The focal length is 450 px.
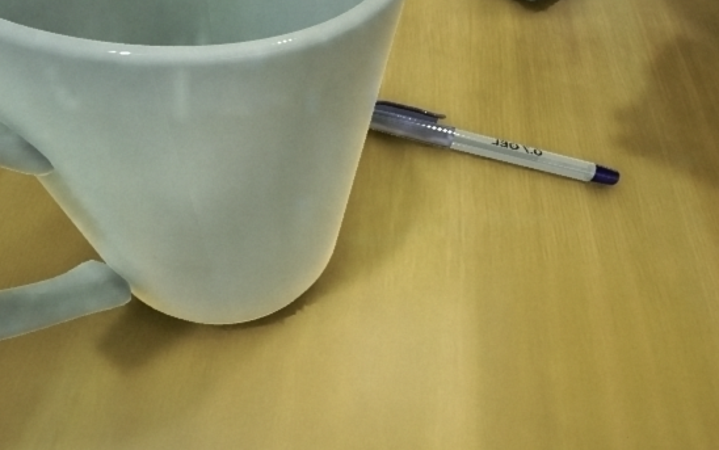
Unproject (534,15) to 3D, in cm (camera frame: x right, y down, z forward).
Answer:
(12.0, -14.1, 30.8)

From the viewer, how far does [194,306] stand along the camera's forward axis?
13.5 cm

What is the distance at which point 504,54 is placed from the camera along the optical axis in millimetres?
279

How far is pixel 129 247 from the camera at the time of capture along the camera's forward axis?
4.16 inches

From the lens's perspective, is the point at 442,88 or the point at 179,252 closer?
the point at 179,252

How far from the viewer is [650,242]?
0.218m

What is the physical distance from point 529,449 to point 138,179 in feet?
0.510

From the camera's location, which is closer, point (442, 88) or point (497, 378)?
point (497, 378)

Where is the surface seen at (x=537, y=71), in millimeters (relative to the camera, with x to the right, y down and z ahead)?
(110, -92, 276)

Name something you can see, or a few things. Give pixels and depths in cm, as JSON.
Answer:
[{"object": "white pen", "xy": [539, 159], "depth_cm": 22.3}]

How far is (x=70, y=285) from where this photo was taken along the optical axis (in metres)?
0.123

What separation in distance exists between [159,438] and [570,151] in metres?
0.233

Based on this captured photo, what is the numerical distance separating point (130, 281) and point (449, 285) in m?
0.120

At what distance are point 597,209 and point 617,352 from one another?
0.075 meters

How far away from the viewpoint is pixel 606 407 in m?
0.170

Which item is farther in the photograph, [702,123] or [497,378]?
[702,123]

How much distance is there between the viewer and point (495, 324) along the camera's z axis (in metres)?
0.181

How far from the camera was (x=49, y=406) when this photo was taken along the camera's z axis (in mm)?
142
